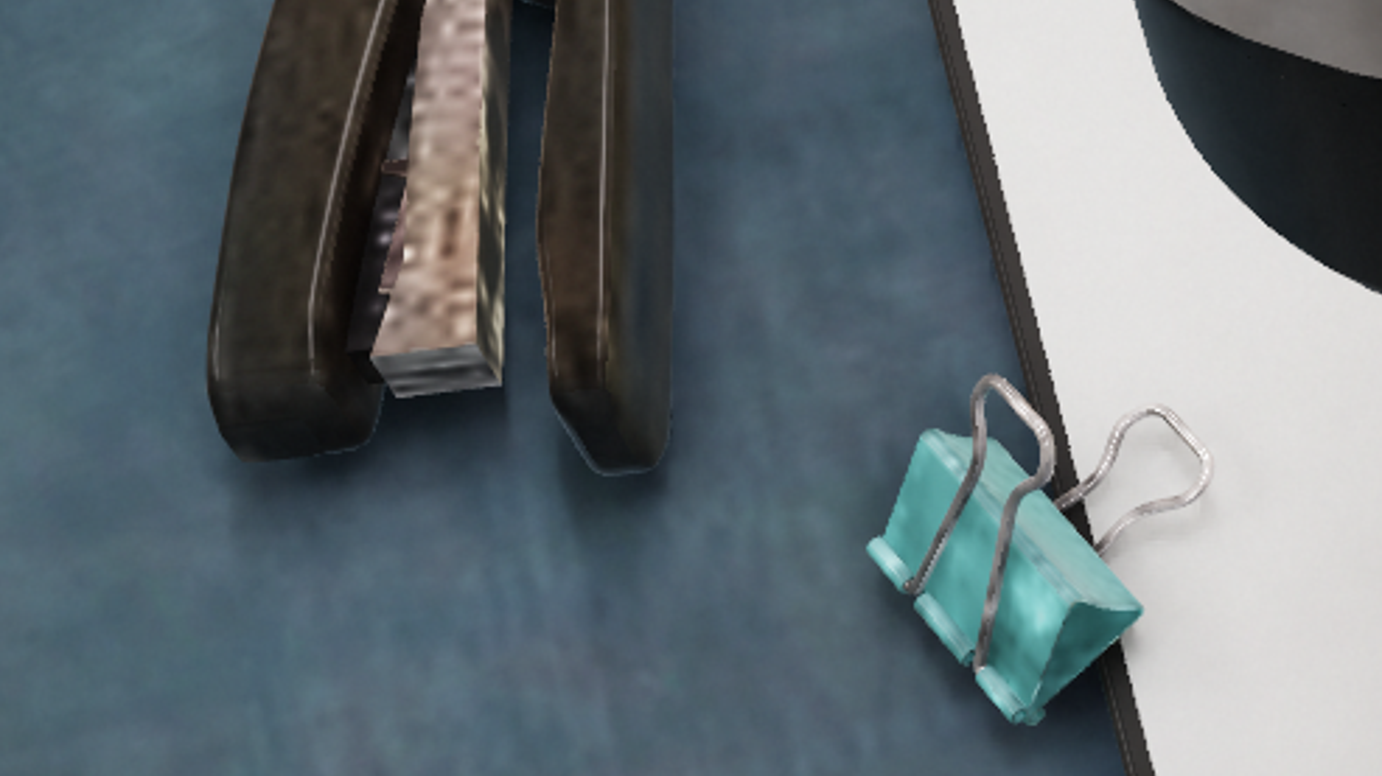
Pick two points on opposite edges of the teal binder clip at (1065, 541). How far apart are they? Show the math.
Physical span ≈ 3.3 cm
Edge pixels: (955, 434), (1142, 616)
Apparent span = √((1142 - 955)² + (616 - 434)²) = 261 px
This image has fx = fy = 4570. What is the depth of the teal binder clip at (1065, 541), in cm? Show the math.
Depth = focal length × physical span / apparent span = 4570 × 3.3 / 261 = 57.8 cm
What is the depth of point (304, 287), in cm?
57.4
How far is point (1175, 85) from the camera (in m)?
0.351
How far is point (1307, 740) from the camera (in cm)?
53.9
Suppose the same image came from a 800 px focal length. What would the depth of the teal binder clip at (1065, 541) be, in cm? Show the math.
Depth = focal length × physical span / apparent span = 800 × 3.3 / 261 = 10.1 cm
